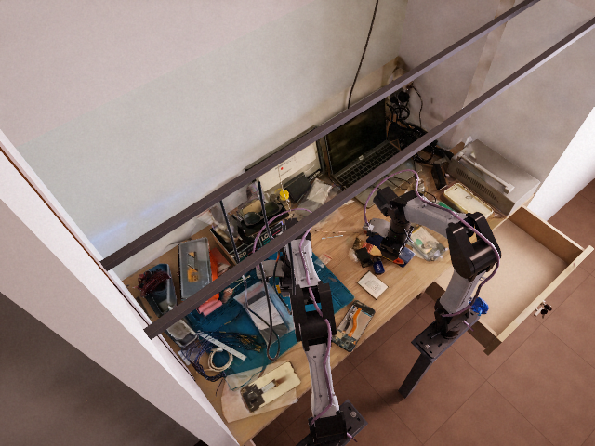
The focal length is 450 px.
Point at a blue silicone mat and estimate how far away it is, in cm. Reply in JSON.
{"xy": [211, 321], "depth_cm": 136.6}
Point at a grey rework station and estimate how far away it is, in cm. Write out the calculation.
Location: (481, 165)
Edge pixels: (459, 151), (525, 200)
Size in pixels = sqrt((525 - 459)^2 + (200 - 151)^2) = 82 px
Real size ≈ 27.3 cm
Depth = focal length * real size / size in pixels = 450 * 27.3 / 82 = 149.8 cm
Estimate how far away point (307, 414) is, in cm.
190.7
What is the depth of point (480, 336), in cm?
142.9
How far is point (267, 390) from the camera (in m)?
1.245
